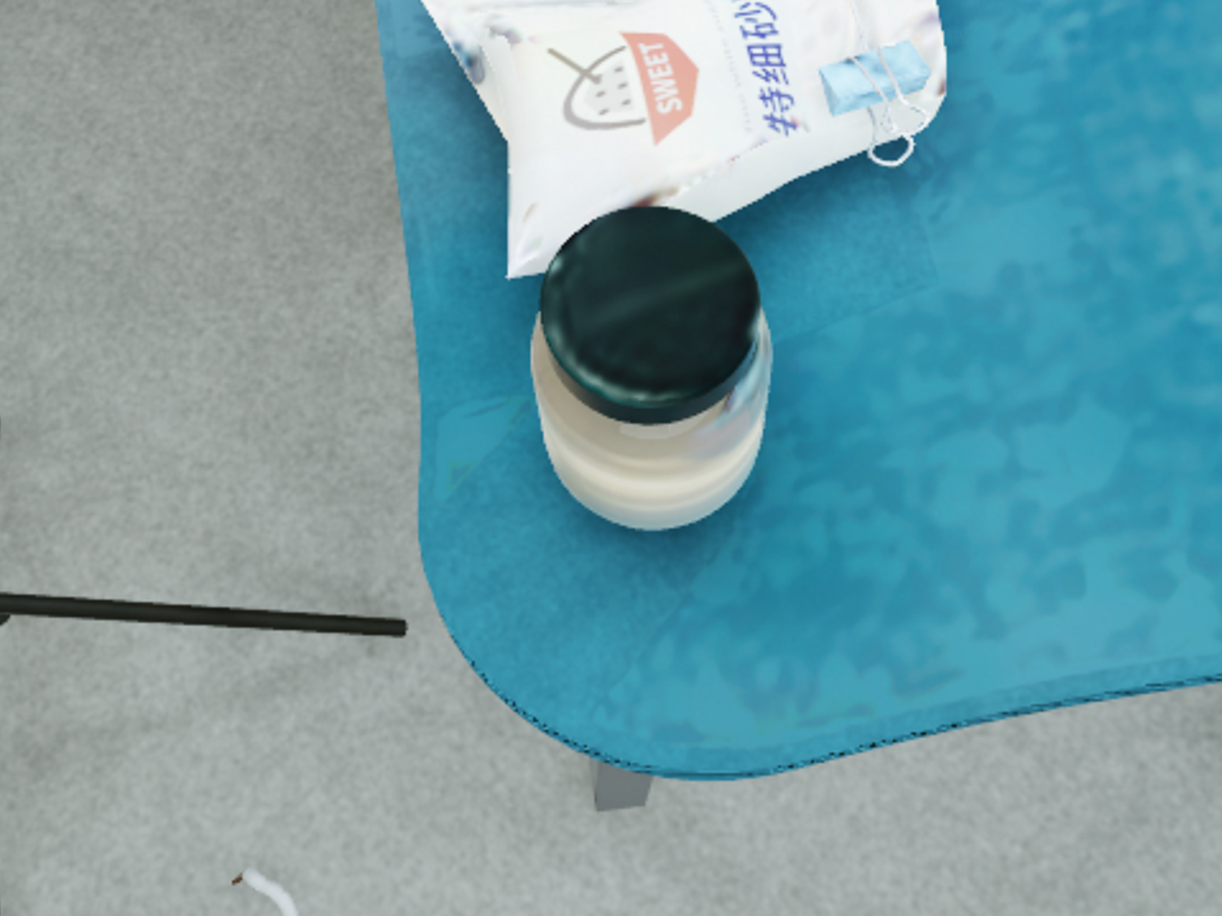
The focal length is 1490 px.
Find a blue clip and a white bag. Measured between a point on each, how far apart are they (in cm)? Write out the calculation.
Blue clip: pixel (843, 75), depth: about 50.2 cm
White bag: pixel (672, 77), depth: about 49.8 cm
Difference across the image: about 5.8 cm
Depth difference = 50.2 - 49.8 = 0.4 cm
Straight-line distance = sqrt(difference across the image^2 + depth difference^2) = sqrt(5.8^2 + 0.4^2) = 5.8 cm
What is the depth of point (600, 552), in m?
0.50
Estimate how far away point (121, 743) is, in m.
1.24
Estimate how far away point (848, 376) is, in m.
0.51
